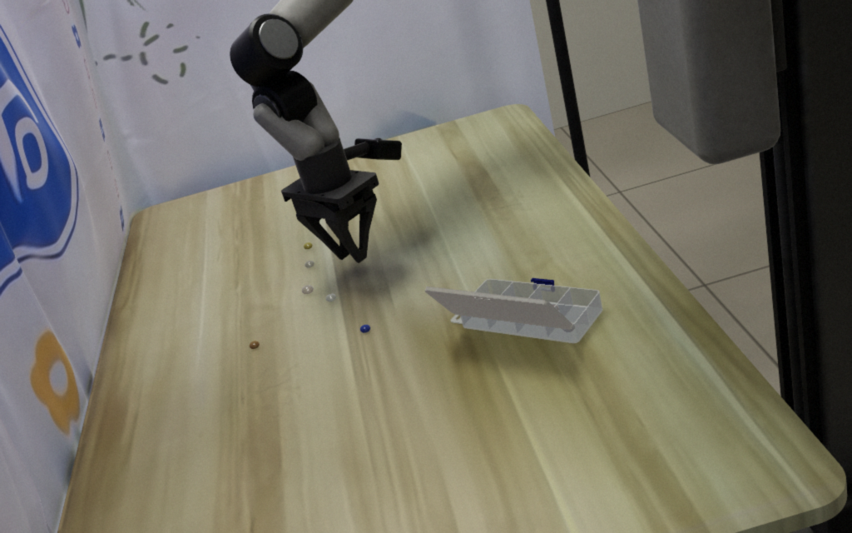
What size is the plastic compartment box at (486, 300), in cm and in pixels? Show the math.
True size ≈ 17.2 cm
Endpoints: (426, 292), (598, 316)
Size in the image = sqrt((598 - 426)^2 + (316 - 292)^2) = 174 px
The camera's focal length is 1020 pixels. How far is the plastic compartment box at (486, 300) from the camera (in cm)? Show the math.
Distance from the camera = focal length * true size / size in the image = 1020 * 17.2 / 174 = 100.8 cm
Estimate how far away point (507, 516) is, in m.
0.798
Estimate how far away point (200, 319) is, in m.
1.214
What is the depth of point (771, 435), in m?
0.808
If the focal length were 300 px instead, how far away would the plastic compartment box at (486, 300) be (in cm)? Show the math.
Distance from the camera = focal length * true size / size in the image = 300 * 17.2 / 174 = 29.7 cm
